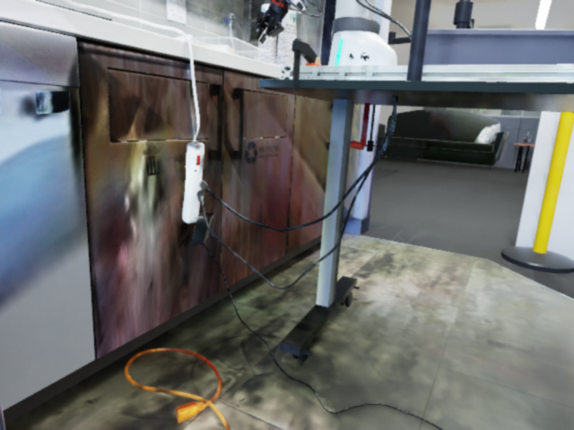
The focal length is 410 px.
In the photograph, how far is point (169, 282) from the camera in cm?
114.2

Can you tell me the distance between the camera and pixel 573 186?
215.8cm

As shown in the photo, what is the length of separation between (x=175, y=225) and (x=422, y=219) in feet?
7.543

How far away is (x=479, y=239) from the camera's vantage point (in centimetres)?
256.6

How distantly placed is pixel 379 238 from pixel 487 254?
0.595 meters

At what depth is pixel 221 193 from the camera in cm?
128.9

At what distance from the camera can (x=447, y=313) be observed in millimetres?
1533

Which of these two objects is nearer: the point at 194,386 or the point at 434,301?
the point at 194,386

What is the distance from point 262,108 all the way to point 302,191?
50.0 cm

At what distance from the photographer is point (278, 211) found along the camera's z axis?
163.9 centimetres

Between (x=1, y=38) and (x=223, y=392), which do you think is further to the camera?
(x=223, y=392)

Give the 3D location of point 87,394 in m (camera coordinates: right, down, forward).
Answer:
(-0.488, 0.440, 0.993)

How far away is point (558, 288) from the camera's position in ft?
6.009

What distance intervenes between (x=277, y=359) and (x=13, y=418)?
642 millimetres

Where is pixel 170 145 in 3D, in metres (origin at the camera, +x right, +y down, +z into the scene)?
(-0.305, -0.183, 1.066)

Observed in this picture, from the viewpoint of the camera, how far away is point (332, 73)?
0.944 m

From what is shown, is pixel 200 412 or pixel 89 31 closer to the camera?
pixel 89 31
